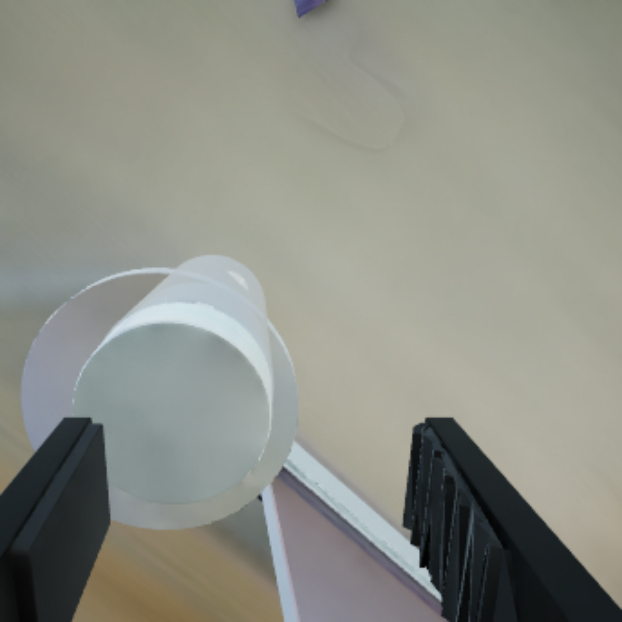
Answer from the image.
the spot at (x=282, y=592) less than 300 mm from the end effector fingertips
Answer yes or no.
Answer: Yes.
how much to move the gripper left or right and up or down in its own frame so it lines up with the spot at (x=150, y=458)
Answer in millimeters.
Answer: Left by 37 mm, down by 27 mm.
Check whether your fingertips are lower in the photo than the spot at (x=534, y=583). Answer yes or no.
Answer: No.
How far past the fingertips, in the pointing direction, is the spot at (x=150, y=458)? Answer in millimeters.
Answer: 56 mm.
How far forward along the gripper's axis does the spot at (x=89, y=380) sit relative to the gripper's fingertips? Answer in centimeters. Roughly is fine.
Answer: 6 cm.
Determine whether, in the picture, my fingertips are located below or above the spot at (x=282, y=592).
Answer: Above.
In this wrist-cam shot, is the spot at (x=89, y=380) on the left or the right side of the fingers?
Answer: Left.
